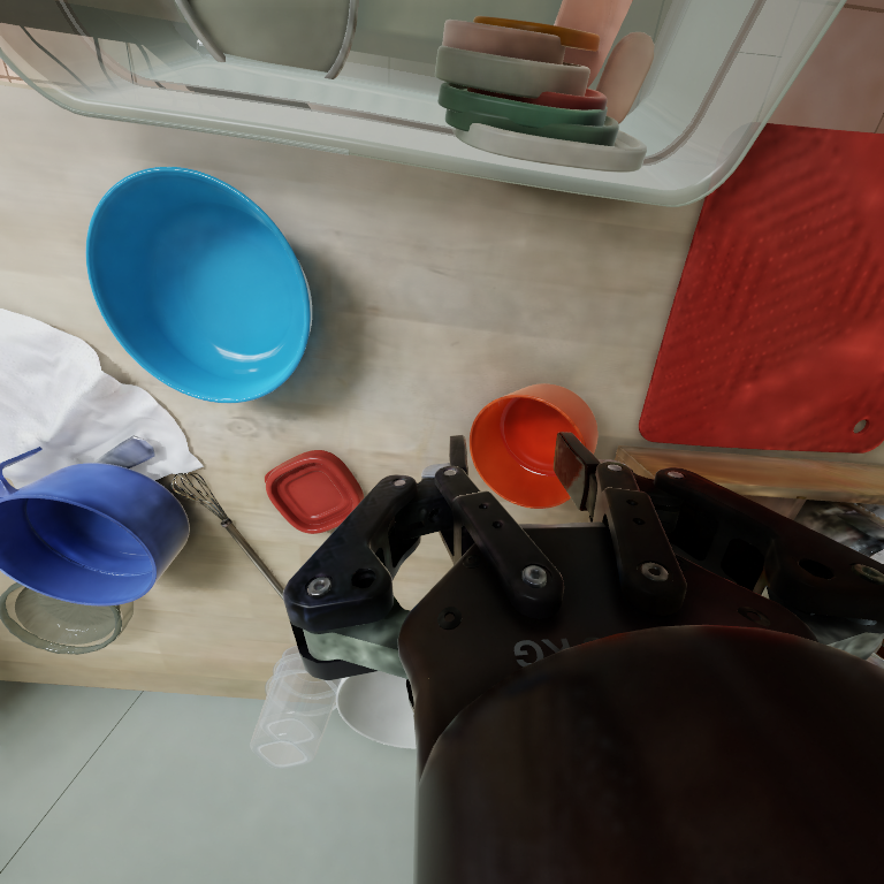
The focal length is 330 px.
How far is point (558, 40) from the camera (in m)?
0.169
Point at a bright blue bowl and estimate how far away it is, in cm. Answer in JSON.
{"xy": [203, 266], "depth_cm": 20.6}
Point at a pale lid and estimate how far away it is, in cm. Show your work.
Pixel: (490, 141)
Edge pixels: (465, 143), (646, 152)
Size in pixels = √((646 − 465)² + (152 − 143)²) = 181 px
Actual size ≈ 9.5 cm
Depth = focal length × actual size ÷ size in pixels = 330 × 9.5 ÷ 181 = 17.3 cm
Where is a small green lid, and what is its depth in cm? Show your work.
Pixel: (583, 135)
Edge pixels: (447, 123), (618, 131)
Size in pixels = √((618 − 447)² + (131 − 123)²) = 171 px
Actual size ≈ 8.8 cm
Depth = focal length × actual size ÷ size in pixels = 330 × 8.8 ÷ 171 = 17.0 cm
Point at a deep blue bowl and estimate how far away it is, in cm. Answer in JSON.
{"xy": [71, 539], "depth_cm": 27.4}
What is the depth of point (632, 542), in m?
0.079
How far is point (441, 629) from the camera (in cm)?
6.7
